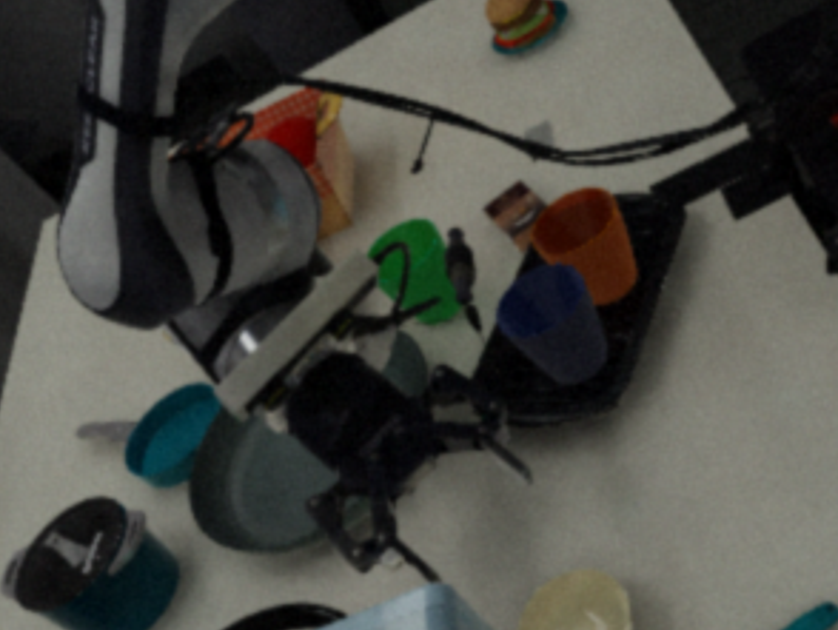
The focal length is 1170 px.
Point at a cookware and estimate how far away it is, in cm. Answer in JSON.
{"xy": [69, 551], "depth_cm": 98.0}
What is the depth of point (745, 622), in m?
0.760
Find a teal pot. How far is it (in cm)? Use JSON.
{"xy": [98, 622], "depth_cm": 98.5}
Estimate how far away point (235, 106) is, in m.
0.807
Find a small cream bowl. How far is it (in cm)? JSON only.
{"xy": [560, 622], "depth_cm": 81.3}
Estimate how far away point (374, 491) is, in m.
0.789
